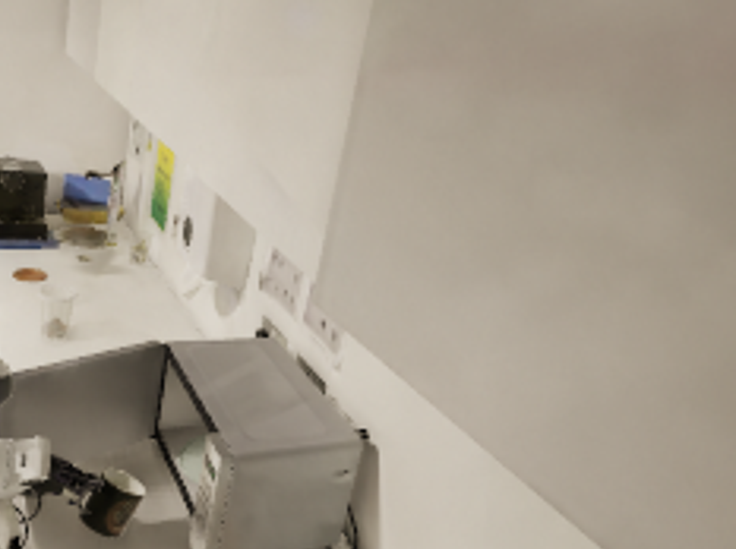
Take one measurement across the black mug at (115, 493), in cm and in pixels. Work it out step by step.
Actual span ≈ 12.2 cm
Endpoints: (94, 529), (127, 473)
Span in the image = √((127 - 94)² + (529 - 473)²) = 65 px
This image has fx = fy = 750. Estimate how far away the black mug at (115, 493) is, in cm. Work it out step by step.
Distance from the camera = focal length × actual span / span in the image = 750 × 12.2 / 65 = 140.8 cm
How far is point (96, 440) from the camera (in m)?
1.573
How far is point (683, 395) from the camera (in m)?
0.532
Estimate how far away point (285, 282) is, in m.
1.769
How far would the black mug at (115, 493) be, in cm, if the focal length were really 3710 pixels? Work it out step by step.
Distance from the camera = focal length × actual span / span in the image = 3710 × 12.2 / 65 = 696.3 cm
